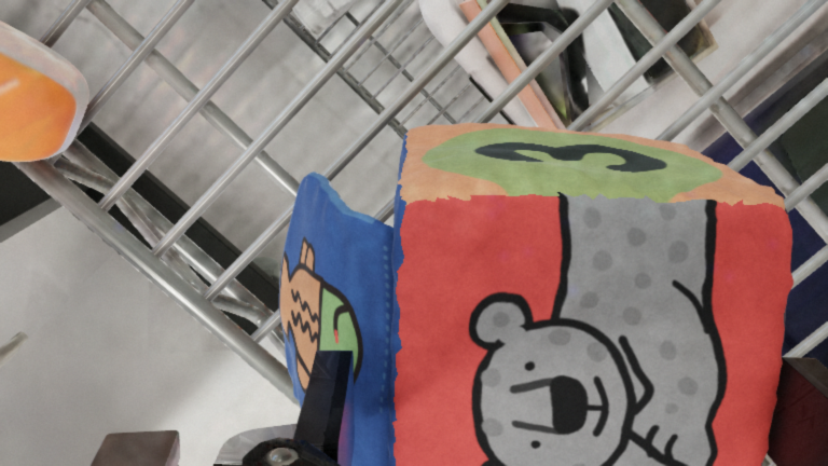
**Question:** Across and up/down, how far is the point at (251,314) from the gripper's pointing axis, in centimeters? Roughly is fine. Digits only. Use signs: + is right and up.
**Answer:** [-8, -2]

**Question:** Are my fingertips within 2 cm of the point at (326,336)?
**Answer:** no

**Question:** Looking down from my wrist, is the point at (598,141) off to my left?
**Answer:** no

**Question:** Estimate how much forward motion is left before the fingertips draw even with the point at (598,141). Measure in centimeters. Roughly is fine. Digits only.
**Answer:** 3

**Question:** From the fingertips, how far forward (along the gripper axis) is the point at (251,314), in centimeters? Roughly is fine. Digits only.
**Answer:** 8

